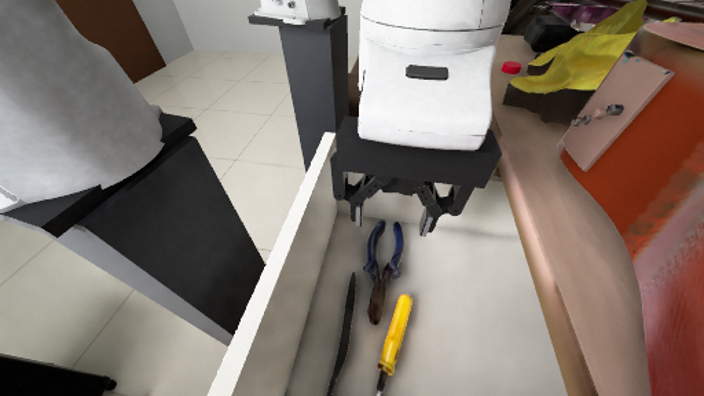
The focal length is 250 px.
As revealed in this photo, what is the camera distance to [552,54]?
40.0cm

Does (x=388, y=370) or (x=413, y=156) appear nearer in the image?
(x=413, y=156)

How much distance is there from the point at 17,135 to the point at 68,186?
0.048 m

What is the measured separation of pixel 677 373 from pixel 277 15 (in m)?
0.802

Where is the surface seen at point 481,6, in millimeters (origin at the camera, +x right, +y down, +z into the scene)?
(64, -94, 124)

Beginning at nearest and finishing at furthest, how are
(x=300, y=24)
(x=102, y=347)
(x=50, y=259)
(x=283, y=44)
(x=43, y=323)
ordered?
(x=300, y=24) → (x=283, y=44) → (x=102, y=347) → (x=43, y=323) → (x=50, y=259)

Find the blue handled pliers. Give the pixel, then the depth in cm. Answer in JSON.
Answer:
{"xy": [378, 299], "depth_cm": 32.8}

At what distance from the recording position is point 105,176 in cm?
23.1

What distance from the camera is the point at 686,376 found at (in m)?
0.104

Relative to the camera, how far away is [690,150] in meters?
0.148

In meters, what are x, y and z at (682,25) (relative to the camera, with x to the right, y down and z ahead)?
(0.266, -0.139, 0.201)

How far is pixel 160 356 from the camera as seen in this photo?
3.047 ft

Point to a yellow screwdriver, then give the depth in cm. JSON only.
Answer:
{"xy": [388, 355], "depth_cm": 28.6}

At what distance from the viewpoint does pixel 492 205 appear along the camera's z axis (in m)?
0.369

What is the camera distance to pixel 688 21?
274 millimetres

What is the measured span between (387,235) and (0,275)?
6.151 feet

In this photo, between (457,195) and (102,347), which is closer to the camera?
(457,195)

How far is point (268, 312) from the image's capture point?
20.3 centimetres

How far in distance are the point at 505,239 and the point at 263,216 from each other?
1.216 metres
